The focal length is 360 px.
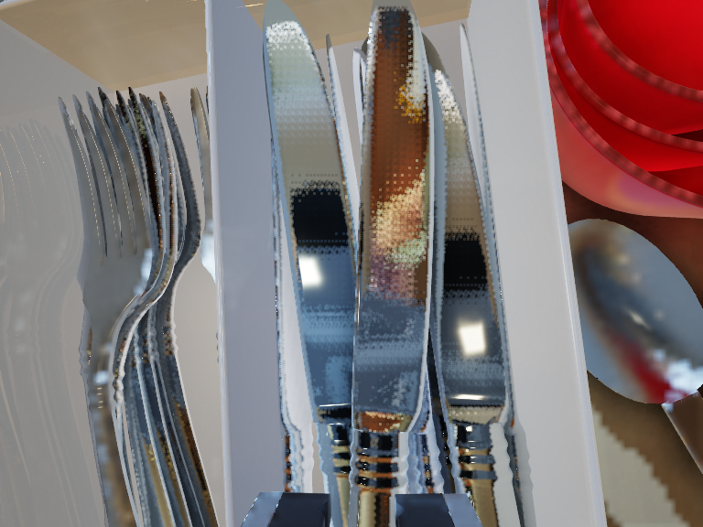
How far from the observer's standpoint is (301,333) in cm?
10.2

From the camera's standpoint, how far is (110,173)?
0.117m

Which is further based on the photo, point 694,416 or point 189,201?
point 189,201

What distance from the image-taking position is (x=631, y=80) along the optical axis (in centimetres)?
7.3

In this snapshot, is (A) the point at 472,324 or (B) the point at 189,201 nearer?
(A) the point at 472,324

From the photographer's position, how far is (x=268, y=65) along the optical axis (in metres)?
0.104

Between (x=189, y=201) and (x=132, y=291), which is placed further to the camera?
(x=189, y=201)

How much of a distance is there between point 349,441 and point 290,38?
0.113m

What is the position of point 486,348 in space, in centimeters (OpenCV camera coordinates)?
(3.6, 2.2, 9.6)

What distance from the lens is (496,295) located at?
9.6 centimetres

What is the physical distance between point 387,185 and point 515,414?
6.7cm

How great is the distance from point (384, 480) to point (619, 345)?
78 millimetres

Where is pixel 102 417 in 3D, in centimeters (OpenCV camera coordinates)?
(-6.8, 4.2, 10.0)

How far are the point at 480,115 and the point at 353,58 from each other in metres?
0.051

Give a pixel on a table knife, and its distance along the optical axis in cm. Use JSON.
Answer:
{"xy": [390, 276], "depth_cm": 9.4}

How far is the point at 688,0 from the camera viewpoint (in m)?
0.098

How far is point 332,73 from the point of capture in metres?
0.111

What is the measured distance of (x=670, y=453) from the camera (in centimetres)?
10.4

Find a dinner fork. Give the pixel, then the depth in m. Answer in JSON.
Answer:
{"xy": [177, 397], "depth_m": 0.117}
